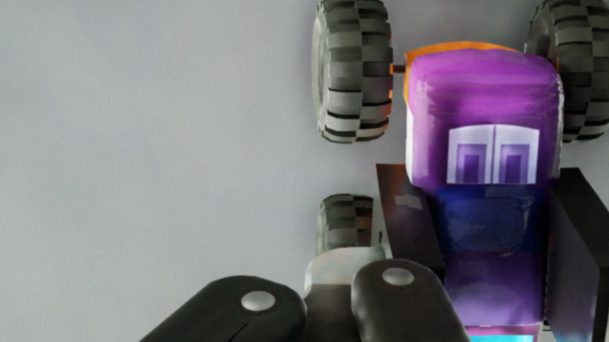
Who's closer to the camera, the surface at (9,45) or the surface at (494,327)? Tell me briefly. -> The surface at (494,327) is nearer.
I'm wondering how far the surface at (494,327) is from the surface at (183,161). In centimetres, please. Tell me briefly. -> Around 8.2 centimetres, point to point.
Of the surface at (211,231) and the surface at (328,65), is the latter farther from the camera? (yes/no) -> No.
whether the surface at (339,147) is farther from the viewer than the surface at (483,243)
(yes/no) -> Yes.
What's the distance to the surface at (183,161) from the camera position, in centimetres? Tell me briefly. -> It's 21.3 centimetres away.
